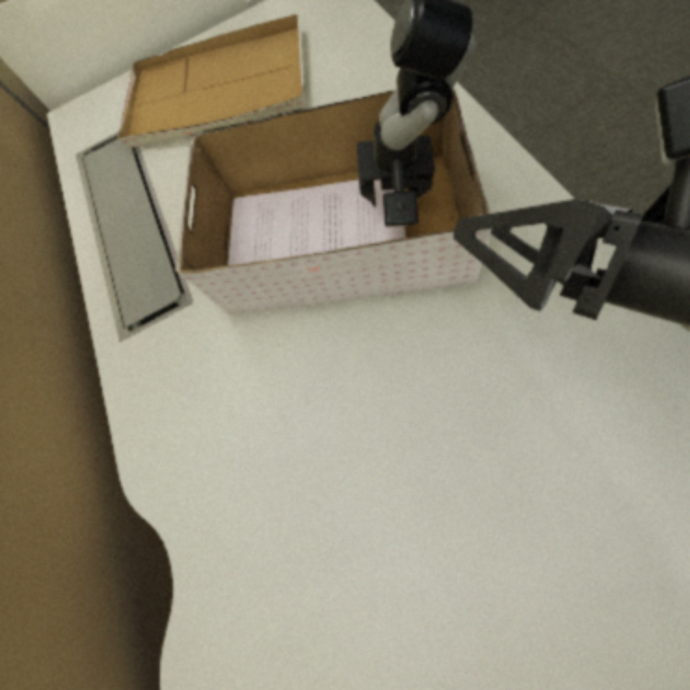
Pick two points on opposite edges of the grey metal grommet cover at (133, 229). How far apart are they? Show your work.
Real size ~ 11.5 cm
Endpoints: (102, 238), (157, 224)
Apparent size = sqrt((157 - 102)**2 + (238 - 224)**2) = 57 px
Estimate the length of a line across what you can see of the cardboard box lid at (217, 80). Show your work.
Real size ~ 40.6 cm
Endpoints: (123, 104), (301, 60)
Apparent size = sqrt((301 - 123)**2 + (104 - 60)**2) = 183 px
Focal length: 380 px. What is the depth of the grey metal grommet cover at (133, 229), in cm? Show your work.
Distance = focal length * real size / apparent size = 380 * 11.5 / 57 = 76.7 cm
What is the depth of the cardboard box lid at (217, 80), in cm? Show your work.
Distance = focal length * real size / apparent size = 380 * 40.6 / 183 = 84.3 cm
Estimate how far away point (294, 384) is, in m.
0.56
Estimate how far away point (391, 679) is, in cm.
41.4
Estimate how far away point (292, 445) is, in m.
0.53
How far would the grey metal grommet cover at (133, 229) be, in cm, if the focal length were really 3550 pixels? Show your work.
Distance = focal length * real size / apparent size = 3550 * 11.5 / 57 = 716.2 cm
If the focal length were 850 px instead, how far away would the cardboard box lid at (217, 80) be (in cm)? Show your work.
Distance = focal length * real size / apparent size = 850 * 40.6 / 183 = 188.6 cm
